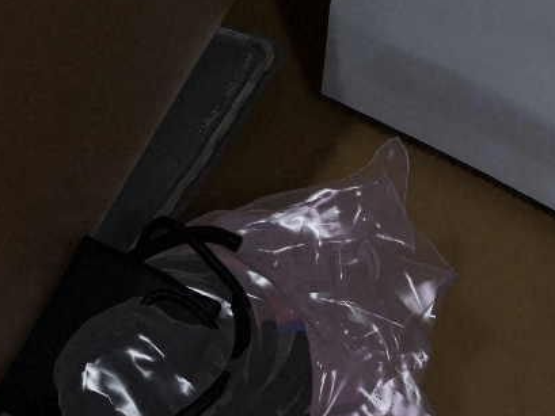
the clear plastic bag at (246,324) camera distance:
27.0 inches
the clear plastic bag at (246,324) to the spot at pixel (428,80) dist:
4.5 inches
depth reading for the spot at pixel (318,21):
32.3 inches
